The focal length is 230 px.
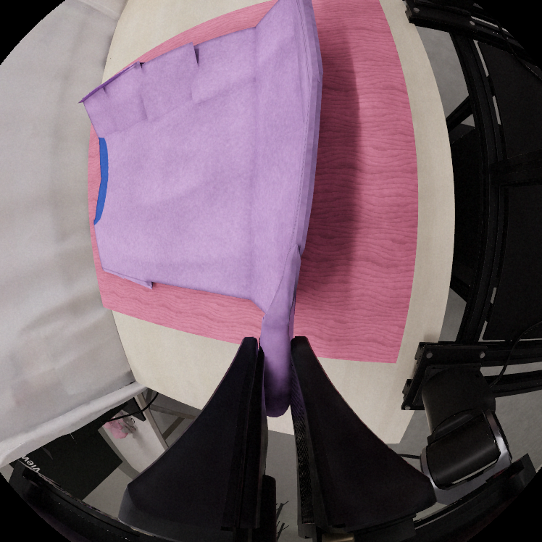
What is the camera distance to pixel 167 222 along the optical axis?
24.6 centimetres

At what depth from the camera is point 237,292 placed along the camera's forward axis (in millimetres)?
237

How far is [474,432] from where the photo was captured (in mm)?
127

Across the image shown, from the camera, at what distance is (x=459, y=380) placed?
0.205 metres

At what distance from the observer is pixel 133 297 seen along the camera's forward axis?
310 mm

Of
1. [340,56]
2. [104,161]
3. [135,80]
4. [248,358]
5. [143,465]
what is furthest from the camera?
[143,465]

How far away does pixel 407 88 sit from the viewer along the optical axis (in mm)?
204

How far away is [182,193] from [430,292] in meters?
0.337

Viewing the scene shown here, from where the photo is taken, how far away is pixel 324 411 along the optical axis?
51mm

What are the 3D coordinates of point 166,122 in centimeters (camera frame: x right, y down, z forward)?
(-12.3, -17.5, 21.6)

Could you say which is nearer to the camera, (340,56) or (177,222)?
(340,56)

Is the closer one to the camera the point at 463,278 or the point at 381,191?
the point at 381,191

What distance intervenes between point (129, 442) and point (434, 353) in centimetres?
145.3

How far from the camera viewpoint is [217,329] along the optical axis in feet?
0.872

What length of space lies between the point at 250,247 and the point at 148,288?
0.565ft

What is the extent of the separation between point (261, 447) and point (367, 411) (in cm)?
40.6

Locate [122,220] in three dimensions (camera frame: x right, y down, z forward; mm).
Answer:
(-205, -69, 272)
